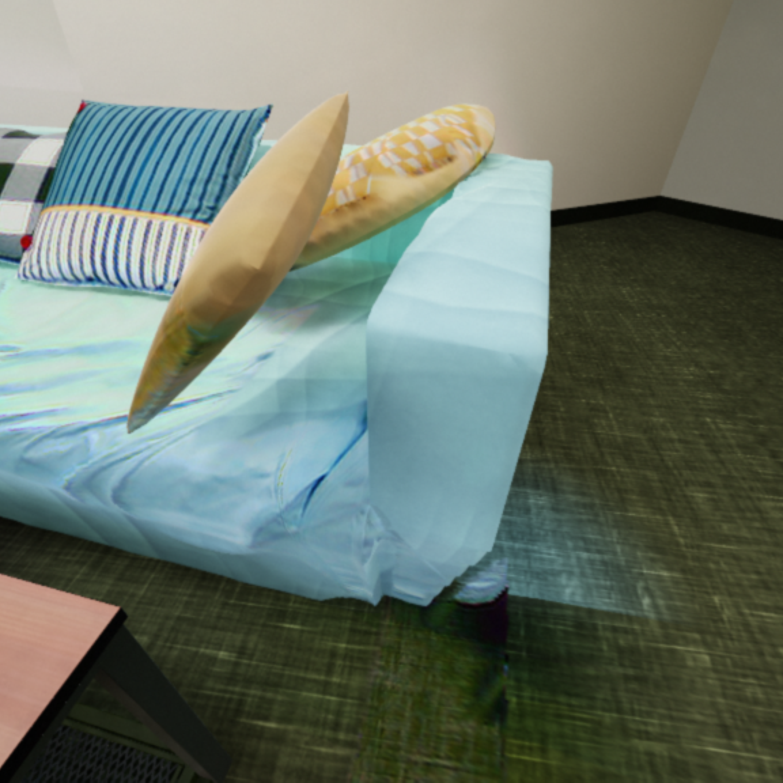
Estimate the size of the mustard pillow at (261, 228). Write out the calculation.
Real size ≈ 37.8 cm
Endpoints: (127, 430), (347, 101)
Size in pixels = sqrt((347 - 127)^2 + (430 - 101)^2) = 396 px
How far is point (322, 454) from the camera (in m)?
0.52
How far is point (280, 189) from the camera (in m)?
0.29
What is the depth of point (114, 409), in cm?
57.8
